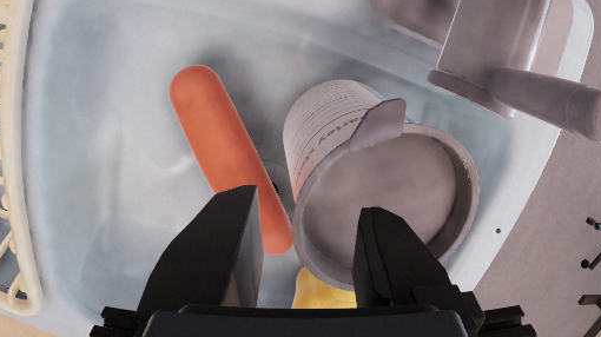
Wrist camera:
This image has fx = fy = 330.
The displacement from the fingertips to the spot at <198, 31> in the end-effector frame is 5.3 cm to the left, 6.2 cm up and 7.6 cm forward.
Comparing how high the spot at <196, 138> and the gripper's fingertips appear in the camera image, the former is higher.
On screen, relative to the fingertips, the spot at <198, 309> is lower.
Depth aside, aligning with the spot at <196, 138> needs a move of 5.0 cm to the left and 1.5 cm up.
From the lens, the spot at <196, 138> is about 14.0 cm away.
